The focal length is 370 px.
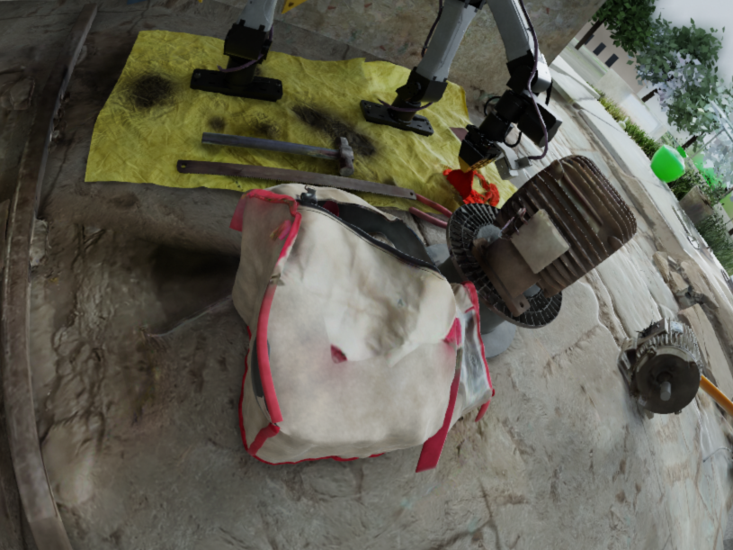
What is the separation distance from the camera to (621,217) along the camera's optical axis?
1.291 feet

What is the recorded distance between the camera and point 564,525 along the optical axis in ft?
1.64

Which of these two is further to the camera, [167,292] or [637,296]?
[637,296]

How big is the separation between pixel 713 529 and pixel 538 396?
47.92 inches

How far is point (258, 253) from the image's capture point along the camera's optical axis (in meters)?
0.34

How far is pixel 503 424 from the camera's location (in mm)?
566

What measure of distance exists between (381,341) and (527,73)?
1.836ft

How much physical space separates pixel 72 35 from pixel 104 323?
0.74 meters

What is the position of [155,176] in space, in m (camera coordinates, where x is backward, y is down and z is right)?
(-0.498, -0.152, -0.329)

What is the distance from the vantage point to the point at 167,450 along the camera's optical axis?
332 millimetres

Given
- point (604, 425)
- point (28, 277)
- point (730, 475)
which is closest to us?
point (28, 277)

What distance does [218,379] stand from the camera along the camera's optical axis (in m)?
0.41

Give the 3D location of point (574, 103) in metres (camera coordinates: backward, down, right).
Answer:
(-2.049, -1.184, 1.383)

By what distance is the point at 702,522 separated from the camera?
691 mm

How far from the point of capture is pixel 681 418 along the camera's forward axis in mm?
907

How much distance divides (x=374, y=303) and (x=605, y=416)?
27.57 inches

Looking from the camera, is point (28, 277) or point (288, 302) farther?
point (28, 277)
